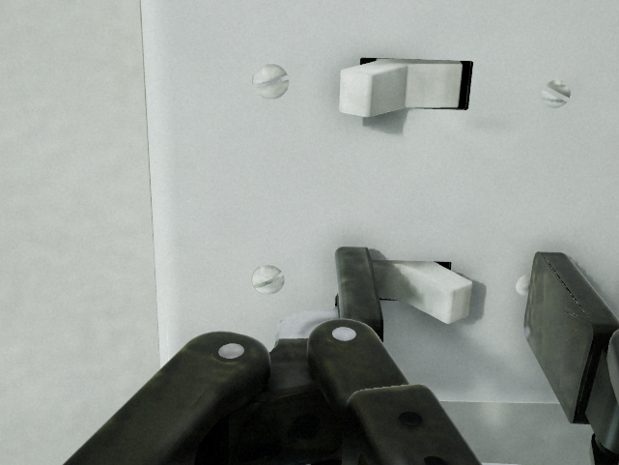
> how far away is the light switch at (x=387, y=82) from the point at (x=152, y=89)
Measure in inches. Return JSON.
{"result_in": 2.0}
> how far away is the light switch at (x=387, y=82) from the camera in this shot
Measure in inches. Return JSON.
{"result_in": 5.7}
> What's the depth to the point at (x=9, y=55)? Measure in inches. Return JSON.
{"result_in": 6.1}
